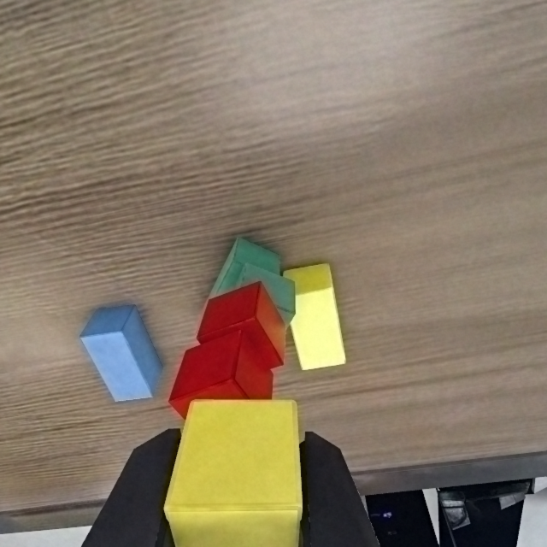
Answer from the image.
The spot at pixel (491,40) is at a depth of 7 inches.
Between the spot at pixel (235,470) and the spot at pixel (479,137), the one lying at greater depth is the spot at pixel (479,137).
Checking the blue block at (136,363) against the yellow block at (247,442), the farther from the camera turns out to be the blue block.
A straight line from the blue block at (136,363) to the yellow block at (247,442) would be 7 inches long.
